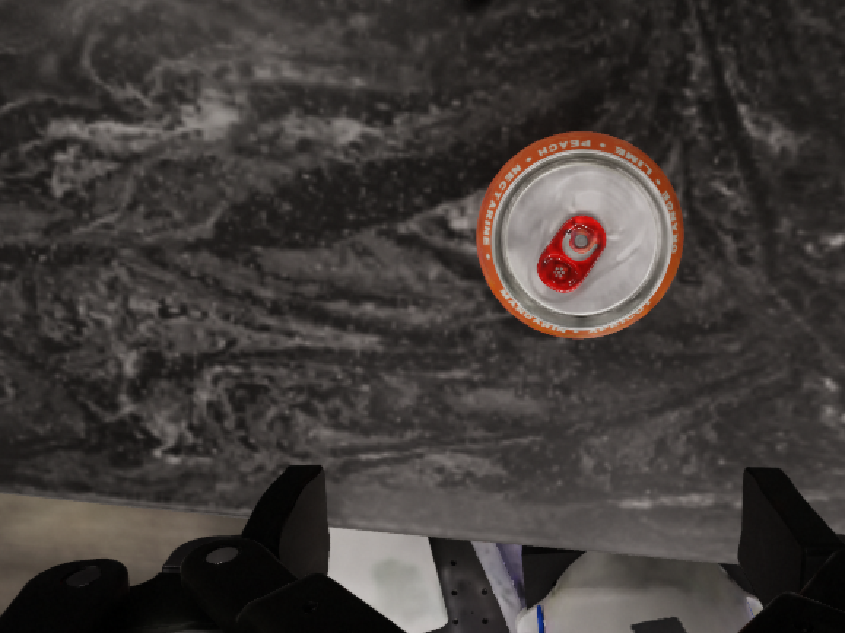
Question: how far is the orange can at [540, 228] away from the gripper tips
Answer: About 9.4 cm straight-line.

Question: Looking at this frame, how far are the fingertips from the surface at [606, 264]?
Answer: Looks like 9.1 cm.

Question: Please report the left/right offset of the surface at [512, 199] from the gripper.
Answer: About 0.3 cm to the left.

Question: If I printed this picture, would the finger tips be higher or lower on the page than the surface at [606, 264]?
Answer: In the picture, the finger tips appear lower than the surface at [606, 264].

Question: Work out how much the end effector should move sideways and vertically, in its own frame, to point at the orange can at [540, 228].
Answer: Move the gripper 0.5 cm to the right and 5.1 cm up.

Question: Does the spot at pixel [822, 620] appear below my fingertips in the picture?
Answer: Yes.

